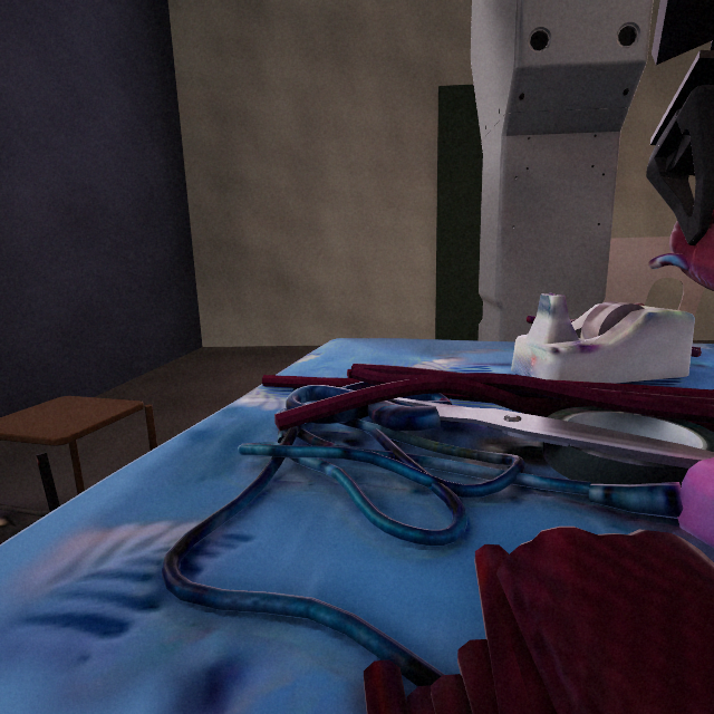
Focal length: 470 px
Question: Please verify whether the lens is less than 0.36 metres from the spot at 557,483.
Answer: yes

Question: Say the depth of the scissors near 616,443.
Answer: around 0.161 metres

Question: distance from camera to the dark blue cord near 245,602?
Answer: around 0.110 metres

